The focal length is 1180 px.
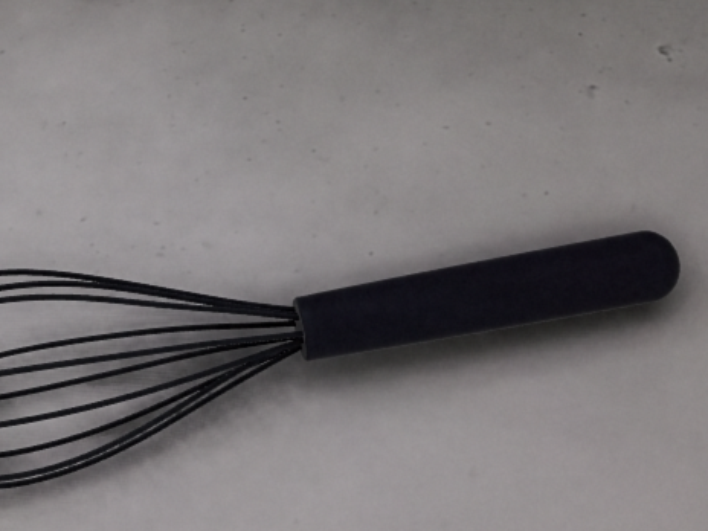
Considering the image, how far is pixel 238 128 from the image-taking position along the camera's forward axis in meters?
0.442

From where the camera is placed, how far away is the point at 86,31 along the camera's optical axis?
46.6 cm

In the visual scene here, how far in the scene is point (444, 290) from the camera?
0.376 m

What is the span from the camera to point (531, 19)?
1.543 feet

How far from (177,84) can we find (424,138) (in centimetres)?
9.7

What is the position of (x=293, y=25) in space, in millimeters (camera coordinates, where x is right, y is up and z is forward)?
(-24, 94, 468)

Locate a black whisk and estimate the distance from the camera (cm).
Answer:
(518, 304), 38.0 cm

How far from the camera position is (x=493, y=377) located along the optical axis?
0.392 meters

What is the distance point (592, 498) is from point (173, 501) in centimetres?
12.9

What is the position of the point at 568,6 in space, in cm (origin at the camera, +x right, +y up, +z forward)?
(8.1, 9.9, 47.4)

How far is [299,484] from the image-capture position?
37.1cm

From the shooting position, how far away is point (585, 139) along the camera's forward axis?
1.448 ft

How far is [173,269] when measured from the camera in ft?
1.347

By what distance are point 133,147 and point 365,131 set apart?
0.283 feet
